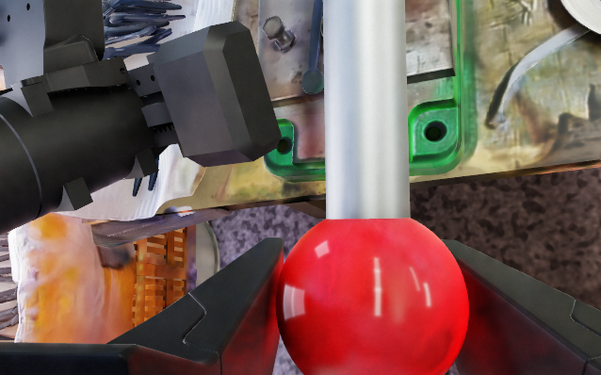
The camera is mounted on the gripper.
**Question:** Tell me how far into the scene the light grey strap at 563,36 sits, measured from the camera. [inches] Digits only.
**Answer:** 13.5

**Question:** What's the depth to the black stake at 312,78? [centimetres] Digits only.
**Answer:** 36.0

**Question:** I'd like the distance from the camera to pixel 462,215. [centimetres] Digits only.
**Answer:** 86.8

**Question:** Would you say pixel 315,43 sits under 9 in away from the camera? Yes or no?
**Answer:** No.

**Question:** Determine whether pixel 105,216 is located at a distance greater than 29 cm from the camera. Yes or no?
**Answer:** Yes.

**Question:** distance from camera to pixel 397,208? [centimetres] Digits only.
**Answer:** 8.6

